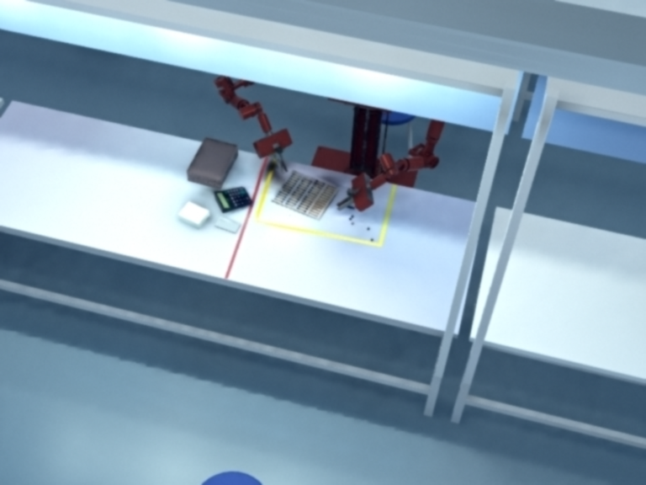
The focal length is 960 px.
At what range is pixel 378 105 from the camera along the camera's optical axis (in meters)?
3.467

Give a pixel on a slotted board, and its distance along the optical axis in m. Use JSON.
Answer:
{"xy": [283, 197], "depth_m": 4.373}

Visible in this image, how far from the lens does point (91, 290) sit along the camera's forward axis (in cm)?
492.4

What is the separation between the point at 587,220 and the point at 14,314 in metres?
3.098

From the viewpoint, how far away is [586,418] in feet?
14.967

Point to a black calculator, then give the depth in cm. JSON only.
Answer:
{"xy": [229, 199], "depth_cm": 433.1}

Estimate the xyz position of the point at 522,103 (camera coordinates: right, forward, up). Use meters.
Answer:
(1.181, 5.676, 0.823)

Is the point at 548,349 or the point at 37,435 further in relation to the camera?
the point at 37,435

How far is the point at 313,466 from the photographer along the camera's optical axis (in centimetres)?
436.3

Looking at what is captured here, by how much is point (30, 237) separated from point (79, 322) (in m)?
0.691

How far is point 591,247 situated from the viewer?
4258mm

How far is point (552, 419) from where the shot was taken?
169.53 inches

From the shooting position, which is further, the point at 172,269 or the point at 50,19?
the point at 172,269

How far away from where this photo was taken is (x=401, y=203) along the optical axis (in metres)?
4.383

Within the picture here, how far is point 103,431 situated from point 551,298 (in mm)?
2117

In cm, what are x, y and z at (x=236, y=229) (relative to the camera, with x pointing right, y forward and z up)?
(-38.1, 424.6, 5.8)

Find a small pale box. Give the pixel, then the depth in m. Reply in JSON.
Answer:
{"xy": [195, 214], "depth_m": 4.250}

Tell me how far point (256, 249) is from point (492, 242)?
1.046 metres

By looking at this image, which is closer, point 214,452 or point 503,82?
point 503,82

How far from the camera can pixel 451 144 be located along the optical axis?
18.568ft
